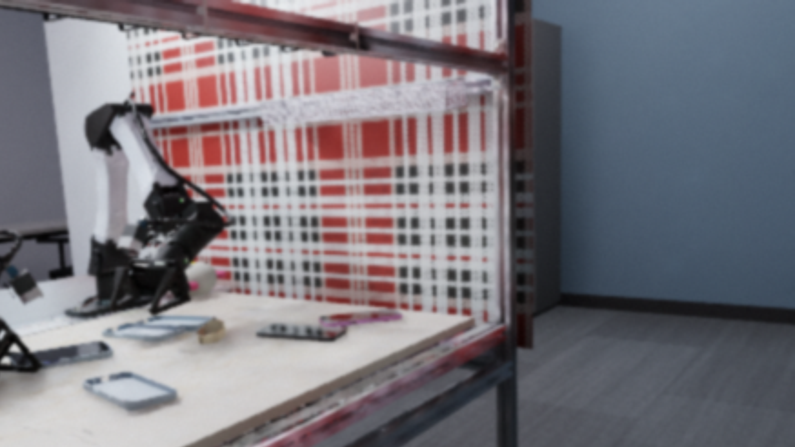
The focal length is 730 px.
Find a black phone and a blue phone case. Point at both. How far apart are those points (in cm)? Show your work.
Black phone: pixel (355, 318), depth ≈ 132.1 cm
Blue phone case: pixel (148, 393), depth ≈ 97.2 cm
Gap across the image ≈ 30.2 cm
Depth gap = 132.1 - 97.2 = 34.9 cm
Total distance = sqrt(gap across the image^2 + depth gap^2) = sqrt(30.2^2 + 34.9^2) = 46.2 cm
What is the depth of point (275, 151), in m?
1.644
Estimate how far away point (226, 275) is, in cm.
180.9
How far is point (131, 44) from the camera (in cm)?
187.5
